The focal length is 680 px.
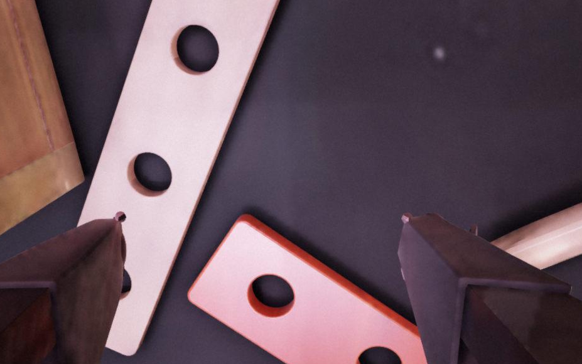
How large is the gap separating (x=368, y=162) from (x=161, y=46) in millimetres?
61

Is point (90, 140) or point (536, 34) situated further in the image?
point (90, 140)

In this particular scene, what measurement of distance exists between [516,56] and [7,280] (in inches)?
4.99

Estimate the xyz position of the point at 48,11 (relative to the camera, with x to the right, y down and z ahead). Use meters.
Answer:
(-0.064, -0.045, 0.180)

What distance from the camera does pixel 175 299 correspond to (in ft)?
0.657

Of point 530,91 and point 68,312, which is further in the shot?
point 530,91

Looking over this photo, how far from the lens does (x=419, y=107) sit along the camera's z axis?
17.3cm

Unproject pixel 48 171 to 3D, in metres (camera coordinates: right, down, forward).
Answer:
(-0.061, -0.003, 0.172)

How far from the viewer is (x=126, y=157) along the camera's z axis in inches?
7.18

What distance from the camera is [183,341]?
0.670 ft

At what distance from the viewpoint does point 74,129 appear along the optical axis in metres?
0.189

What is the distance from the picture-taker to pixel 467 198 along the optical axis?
0.178m

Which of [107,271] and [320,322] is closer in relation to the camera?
[107,271]

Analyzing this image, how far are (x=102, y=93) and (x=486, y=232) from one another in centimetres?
10.9

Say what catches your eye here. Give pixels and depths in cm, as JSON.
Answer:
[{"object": "light wooden strip", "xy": [155, 114], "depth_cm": 17.7}, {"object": "orange strip", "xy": [319, 327], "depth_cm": 18.8}]

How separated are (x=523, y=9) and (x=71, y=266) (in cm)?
12.1

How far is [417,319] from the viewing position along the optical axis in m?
0.113

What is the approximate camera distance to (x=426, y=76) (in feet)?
0.558
